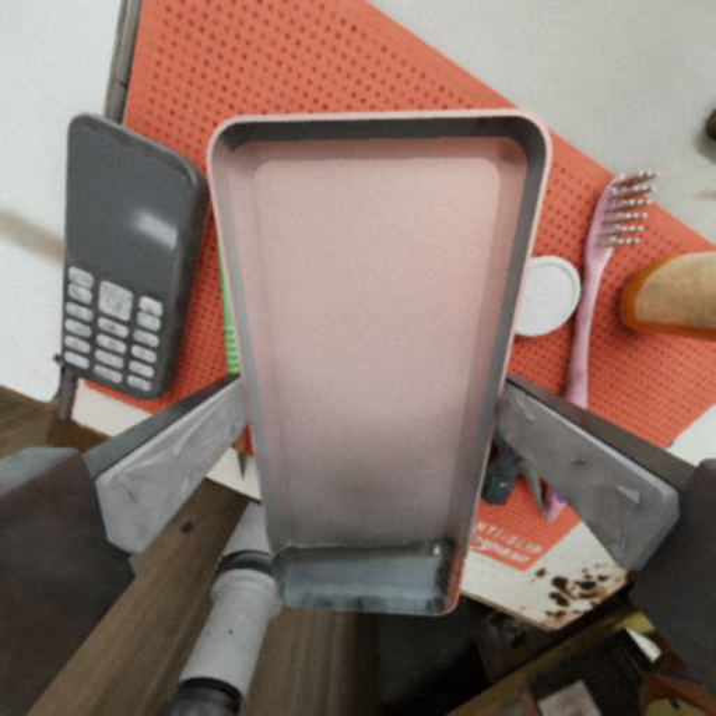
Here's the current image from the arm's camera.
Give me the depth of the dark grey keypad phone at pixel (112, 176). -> 0.083 metres
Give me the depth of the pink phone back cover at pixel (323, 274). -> 0.060 metres
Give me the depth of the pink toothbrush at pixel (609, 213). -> 0.089 metres
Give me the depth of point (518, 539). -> 0.148 metres
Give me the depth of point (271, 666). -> 0.657 metres
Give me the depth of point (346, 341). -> 0.065 metres
